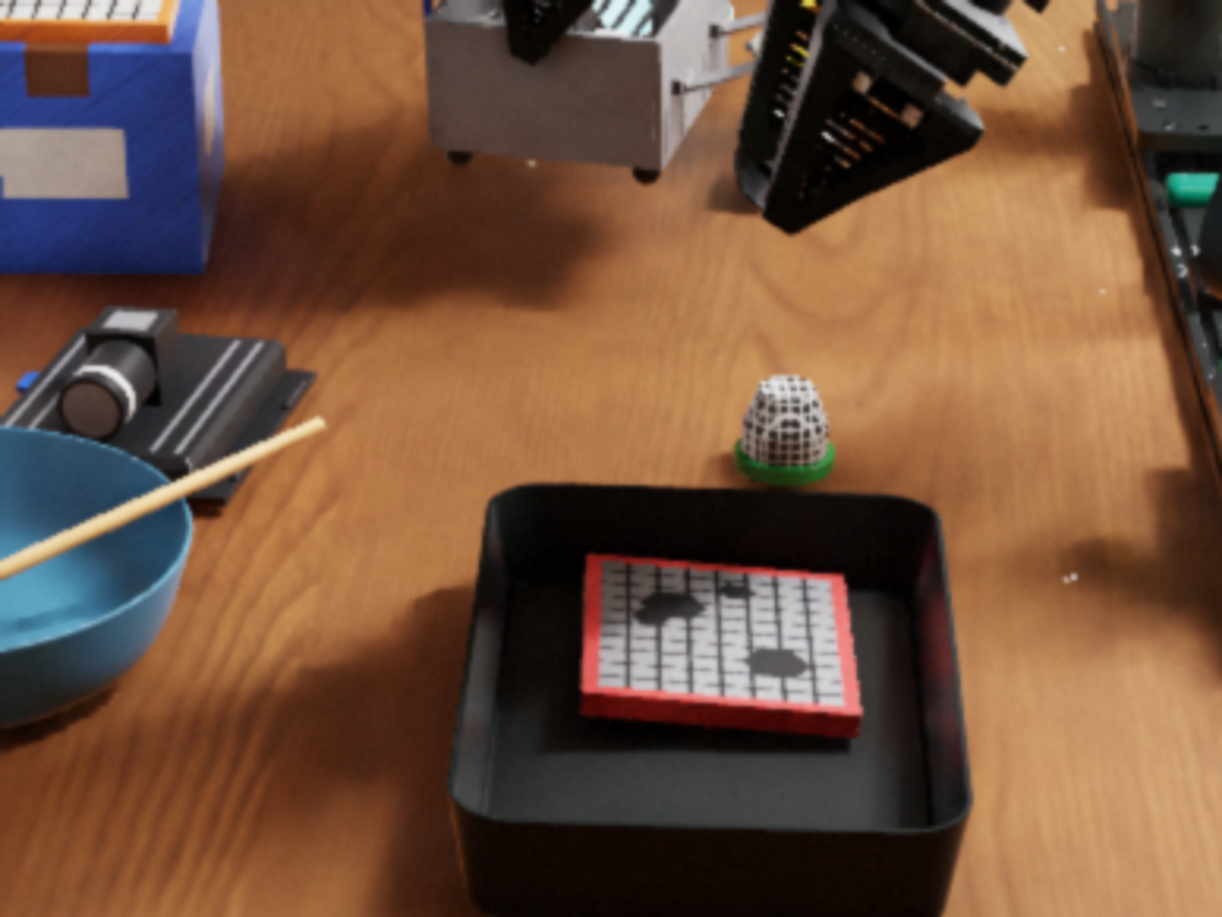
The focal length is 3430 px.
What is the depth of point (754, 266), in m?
1.736
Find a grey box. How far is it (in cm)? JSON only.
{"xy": [559, 99], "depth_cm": 162.6}
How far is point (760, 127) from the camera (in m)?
1.255
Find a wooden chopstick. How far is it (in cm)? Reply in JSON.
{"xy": [146, 502], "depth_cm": 135.9}
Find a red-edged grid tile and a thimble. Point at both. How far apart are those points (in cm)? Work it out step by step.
Red-edged grid tile: pixel (644, 644), depth ~ 133.3 cm
Thimble: pixel (801, 445), depth ~ 150.9 cm
Gap in the image plane ~ 10.5 cm
Depth gap = 150.9 - 133.3 = 17.6 cm
Distance = sqrt(gap in the image plane**2 + depth gap**2) = sqrt(10.5**2 + 17.6**2) = 20.5 cm
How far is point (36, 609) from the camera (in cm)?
138.2
